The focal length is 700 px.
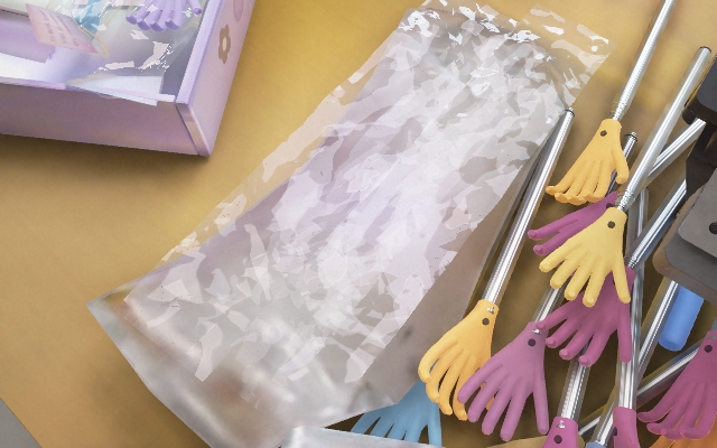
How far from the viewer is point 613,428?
0.318m

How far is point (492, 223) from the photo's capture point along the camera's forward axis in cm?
37.7

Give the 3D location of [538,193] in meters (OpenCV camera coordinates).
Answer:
(0.100, -0.017, 0.387)

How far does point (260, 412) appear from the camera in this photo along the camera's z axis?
0.311 m

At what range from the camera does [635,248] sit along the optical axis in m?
0.356

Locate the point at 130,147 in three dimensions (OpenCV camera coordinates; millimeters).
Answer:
(-137, -46, 421)

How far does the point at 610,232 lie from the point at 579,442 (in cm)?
10.3

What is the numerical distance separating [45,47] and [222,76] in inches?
4.94

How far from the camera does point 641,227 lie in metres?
0.374

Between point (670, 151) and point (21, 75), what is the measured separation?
0.395 metres

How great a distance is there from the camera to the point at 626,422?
0.310 metres

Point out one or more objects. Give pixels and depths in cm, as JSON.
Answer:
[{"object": "pink back scratcher", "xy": [522, 357], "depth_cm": 34.4}, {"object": "clear plastic bag", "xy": [254, 317], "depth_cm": 32.9}, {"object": "yellow back scratcher", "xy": [606, 152], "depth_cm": 39.1}]

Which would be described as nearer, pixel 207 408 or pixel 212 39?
pixel 207 408

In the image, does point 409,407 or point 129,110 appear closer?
point 409,407

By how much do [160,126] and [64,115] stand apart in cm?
5.7

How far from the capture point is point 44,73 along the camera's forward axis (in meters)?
0.445

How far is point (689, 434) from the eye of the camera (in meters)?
0.306

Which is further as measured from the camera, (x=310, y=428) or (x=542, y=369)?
(x=542, y=369)
